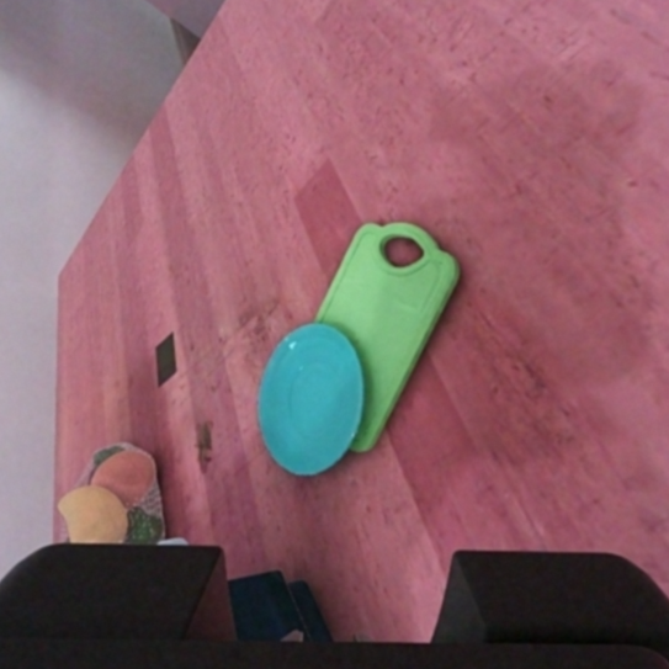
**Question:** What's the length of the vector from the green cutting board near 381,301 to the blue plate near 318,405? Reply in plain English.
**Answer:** It's about 81 mm.

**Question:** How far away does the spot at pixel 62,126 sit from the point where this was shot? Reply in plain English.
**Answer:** I'd estimate 1261 mm.

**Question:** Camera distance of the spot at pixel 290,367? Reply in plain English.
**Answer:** About 321 mm.

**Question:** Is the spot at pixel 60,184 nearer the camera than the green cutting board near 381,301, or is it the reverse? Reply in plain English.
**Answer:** Closer: the green cutting board near 381,301

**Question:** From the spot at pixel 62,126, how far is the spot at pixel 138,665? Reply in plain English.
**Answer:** 1564 mm

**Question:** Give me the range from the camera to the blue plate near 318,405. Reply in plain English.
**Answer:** The camera is 297 mm from the blue plate near 318,405.

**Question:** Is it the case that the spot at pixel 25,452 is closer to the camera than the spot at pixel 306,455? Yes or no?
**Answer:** No.

